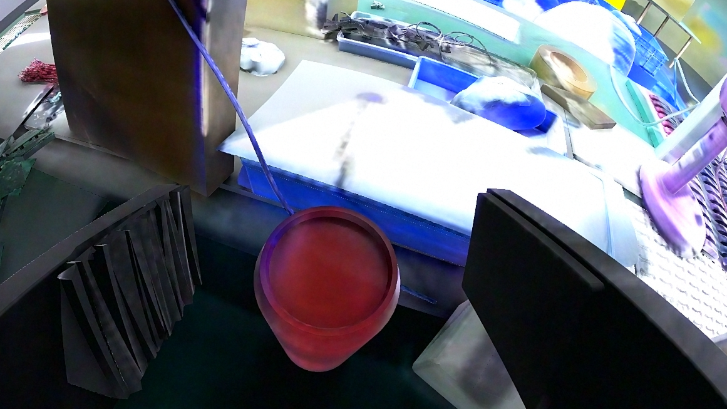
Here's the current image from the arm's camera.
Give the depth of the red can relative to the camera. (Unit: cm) 11.6 centimetres
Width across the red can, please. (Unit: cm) 5.4 centimetres
